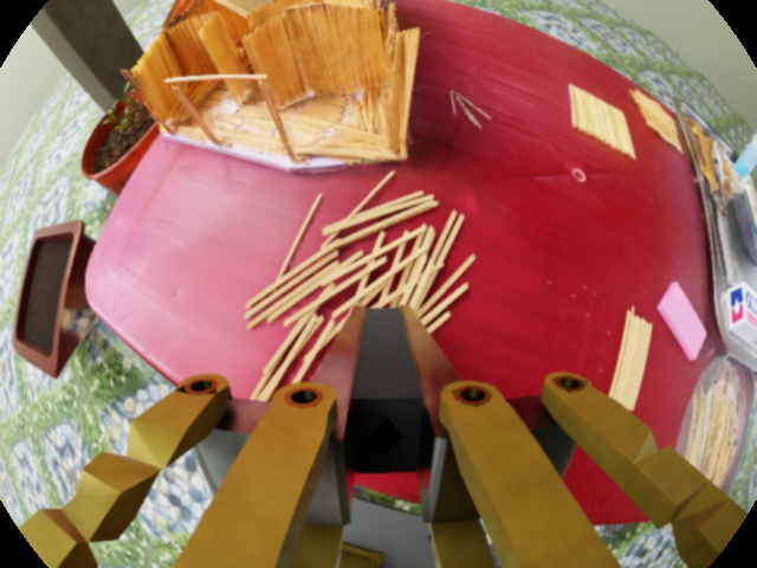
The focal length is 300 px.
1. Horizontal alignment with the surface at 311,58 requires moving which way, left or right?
Confirmed: left.
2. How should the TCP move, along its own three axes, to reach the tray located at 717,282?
It's 25.1cm right, 2.0cm up and 0.5cm forward in the gripper's frame.
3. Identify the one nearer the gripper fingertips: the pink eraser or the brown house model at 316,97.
Go with the brown house model.
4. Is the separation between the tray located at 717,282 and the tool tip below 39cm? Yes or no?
yes
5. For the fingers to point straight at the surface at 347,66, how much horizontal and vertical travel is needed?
Just 2.0cm left and 14.3cm up.
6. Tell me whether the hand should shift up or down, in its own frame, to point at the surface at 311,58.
For pointing at the surface at 311,58, the required vertical shift in the gripper's own frame is up.
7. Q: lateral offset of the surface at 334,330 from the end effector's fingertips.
Close to 2.2cm left.
